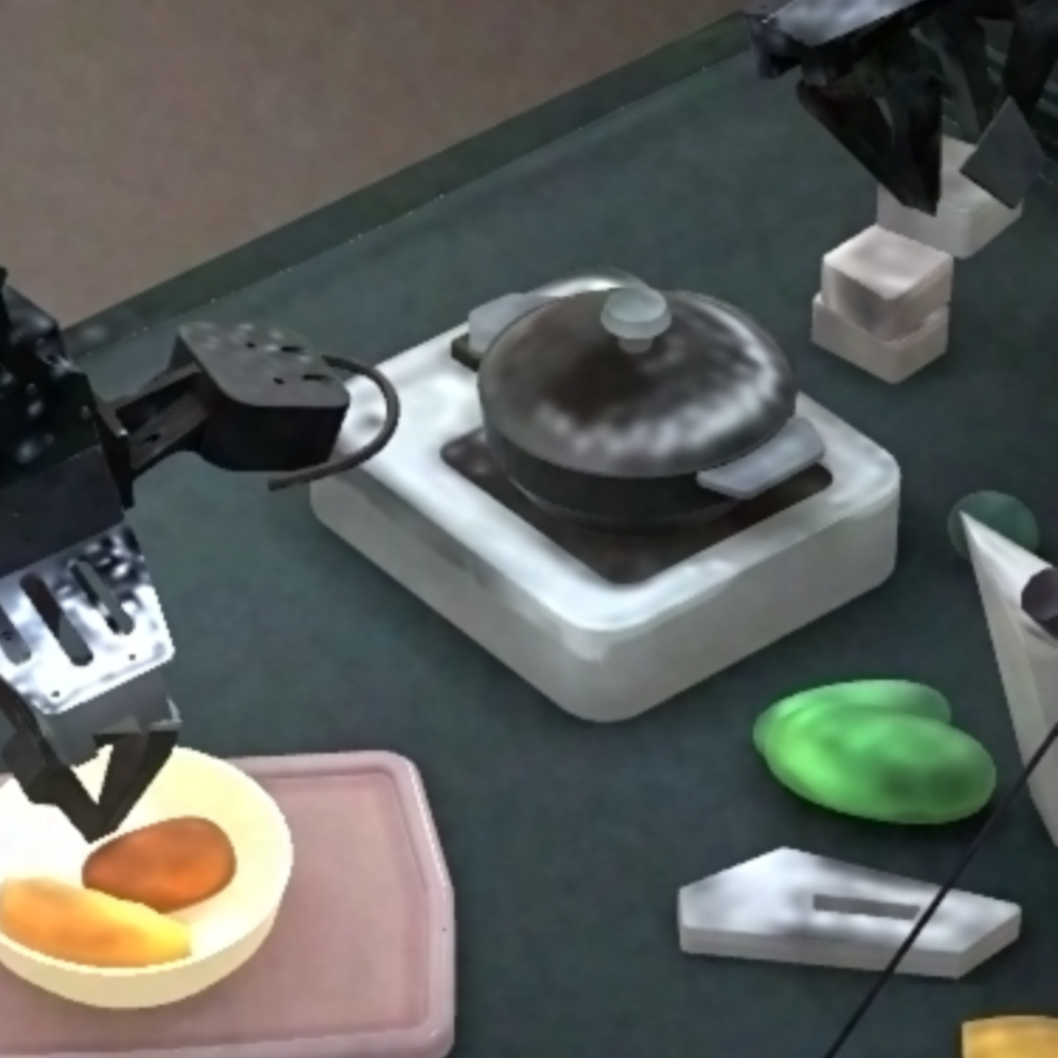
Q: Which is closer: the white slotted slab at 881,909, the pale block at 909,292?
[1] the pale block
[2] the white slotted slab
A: 2
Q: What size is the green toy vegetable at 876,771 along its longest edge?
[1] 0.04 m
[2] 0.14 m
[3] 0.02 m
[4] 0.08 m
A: 4
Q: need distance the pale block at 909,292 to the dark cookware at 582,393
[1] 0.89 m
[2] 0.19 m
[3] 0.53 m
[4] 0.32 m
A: 2
